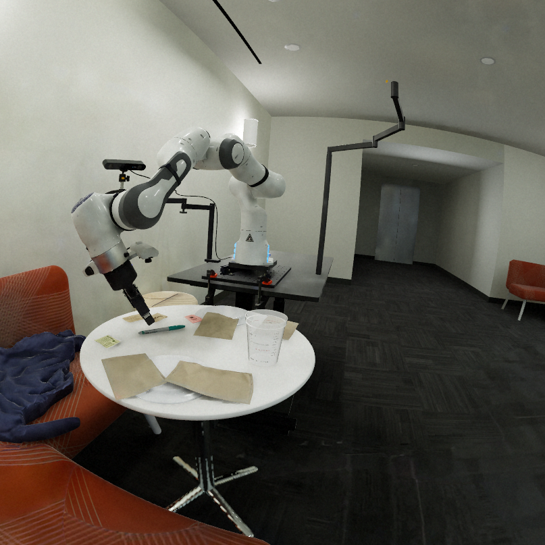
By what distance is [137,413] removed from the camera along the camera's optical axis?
1.34m

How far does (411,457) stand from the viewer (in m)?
1.13

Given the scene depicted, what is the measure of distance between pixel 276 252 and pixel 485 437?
74.03 inches

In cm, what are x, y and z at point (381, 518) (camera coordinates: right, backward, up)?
(42.1, -80.2, -94.1)

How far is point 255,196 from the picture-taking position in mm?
1204

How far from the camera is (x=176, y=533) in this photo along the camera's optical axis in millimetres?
409

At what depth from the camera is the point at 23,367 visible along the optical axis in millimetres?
790

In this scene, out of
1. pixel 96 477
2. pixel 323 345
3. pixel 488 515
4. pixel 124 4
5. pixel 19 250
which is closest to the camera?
pixel 96 477

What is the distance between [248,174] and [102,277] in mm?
1132

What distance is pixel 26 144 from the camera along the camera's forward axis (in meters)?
0.92

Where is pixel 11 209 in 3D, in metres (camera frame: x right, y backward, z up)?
(-1.143, -0.920, 0.278)

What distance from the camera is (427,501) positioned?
849 mm

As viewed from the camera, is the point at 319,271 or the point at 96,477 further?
the point at 319,271

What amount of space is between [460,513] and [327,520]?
569 mm

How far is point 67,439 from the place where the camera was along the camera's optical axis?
623 millimetres

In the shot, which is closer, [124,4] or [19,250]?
[19,250]

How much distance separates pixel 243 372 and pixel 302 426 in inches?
39.45
